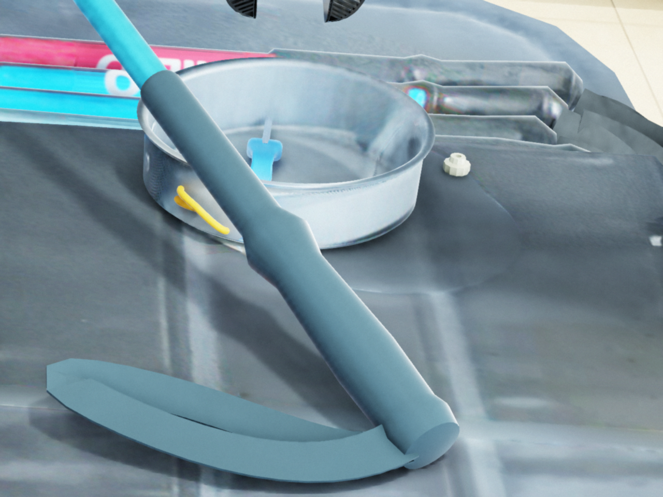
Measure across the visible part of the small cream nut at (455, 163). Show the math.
True size ≈ 1.5 cm
Opposite edges: (443, 162), (470, 166)
Size in pixels = √((470 - 443)² + (166 - 162)²) = 27 px
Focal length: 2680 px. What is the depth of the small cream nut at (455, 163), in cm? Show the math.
Distance from the camera = focal length × true size / size in pixels = 2680 × 1.5 / 27 = 148.9 cm
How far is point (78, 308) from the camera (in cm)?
128.8
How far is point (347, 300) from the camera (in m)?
1.210
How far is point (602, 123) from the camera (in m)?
1.704
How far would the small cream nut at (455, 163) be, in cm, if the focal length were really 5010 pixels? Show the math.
Distance from the camera = focal length × true size / size in pixels = 5010 × 1.5 / 27 = 278.3 cm
